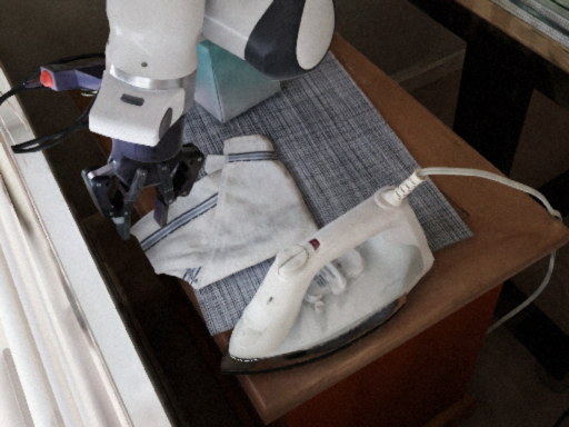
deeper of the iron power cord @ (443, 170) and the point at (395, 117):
point at (395, 117)
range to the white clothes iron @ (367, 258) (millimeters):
673
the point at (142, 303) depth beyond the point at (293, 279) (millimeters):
862
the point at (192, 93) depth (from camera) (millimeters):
629
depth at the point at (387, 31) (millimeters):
1664
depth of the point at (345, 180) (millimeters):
822
